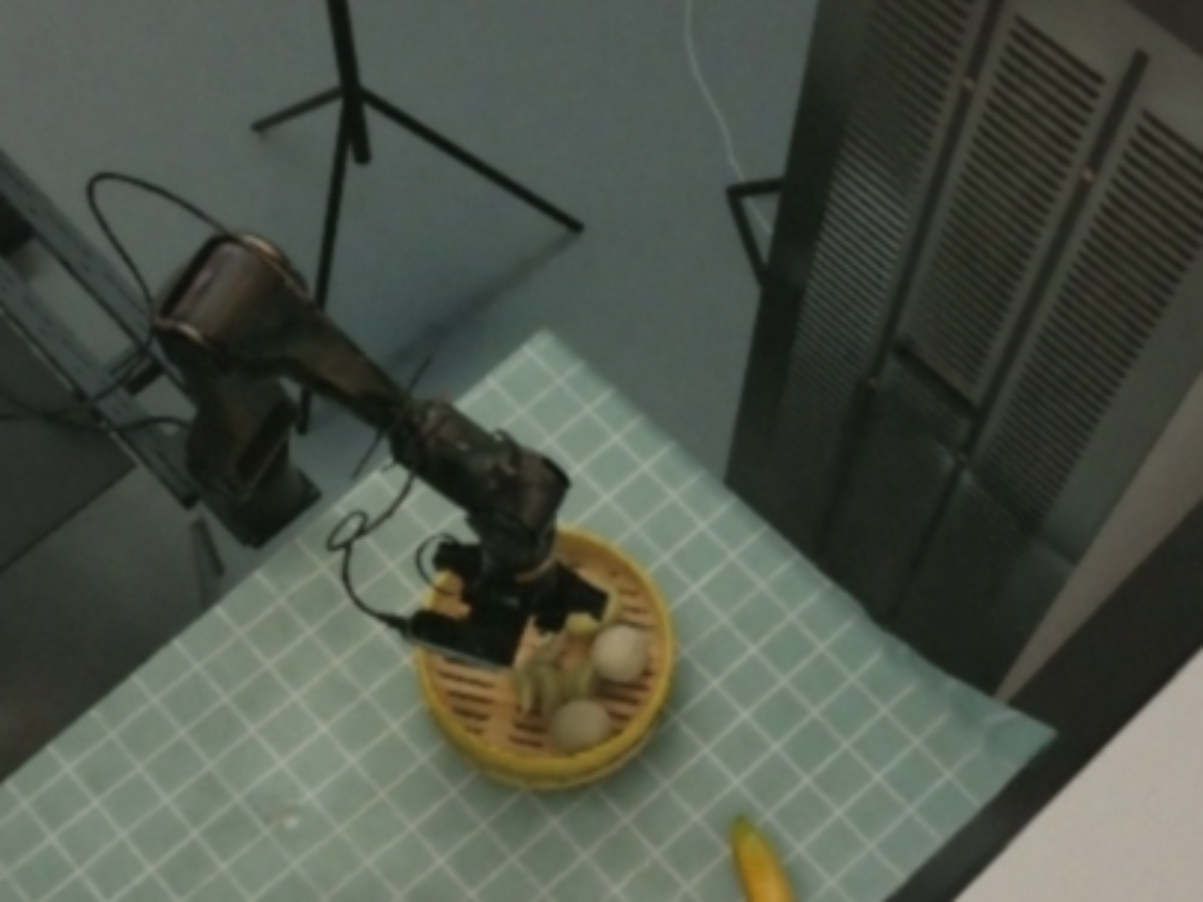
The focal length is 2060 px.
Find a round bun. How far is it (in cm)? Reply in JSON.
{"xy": [573, 736], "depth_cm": 172.4}
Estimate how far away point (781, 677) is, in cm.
180.6
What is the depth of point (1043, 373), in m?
1.69
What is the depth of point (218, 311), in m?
1.44
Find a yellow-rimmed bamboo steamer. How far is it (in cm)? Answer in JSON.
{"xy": [531, 772], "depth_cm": 173.9}
